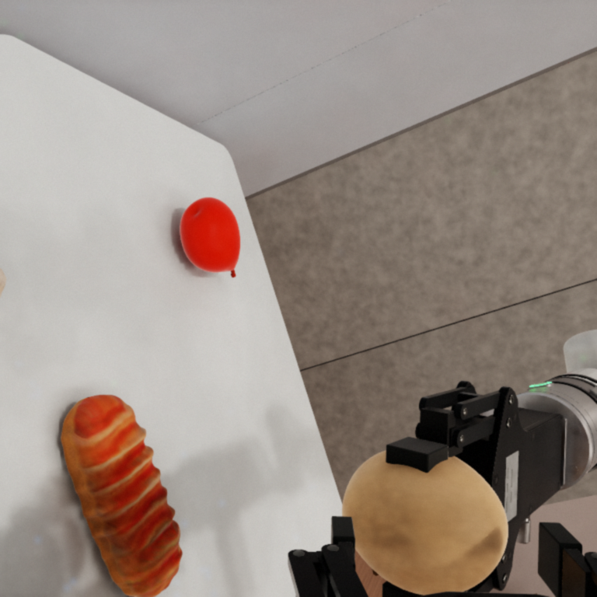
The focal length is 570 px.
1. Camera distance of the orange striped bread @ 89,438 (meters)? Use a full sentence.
Measured from the camera, the orange striped bread @ 89,438 is 0.385 meters away.
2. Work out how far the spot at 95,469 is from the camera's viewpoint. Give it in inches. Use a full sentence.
Seen from the camera, the spot at 95,469 lies at a depth of 15.1 inches.
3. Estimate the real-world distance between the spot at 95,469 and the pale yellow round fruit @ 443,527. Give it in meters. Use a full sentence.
The distance separating the spot at 95,469 and the pale yellow round fruit @ 443,527 is roughly 0.270 meters.
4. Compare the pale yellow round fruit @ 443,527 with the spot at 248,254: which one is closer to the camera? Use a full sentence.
In this photo, of the pale yellow round fruit @ 443,527 and the spot at 248,254, the one closer to the camera is the pale yellow round fruit @ 443,527.
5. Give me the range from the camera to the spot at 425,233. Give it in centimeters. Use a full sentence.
The z-distance from the camera to the spot at 425,233 is 110.0 centimeters.
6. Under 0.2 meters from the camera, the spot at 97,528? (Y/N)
N
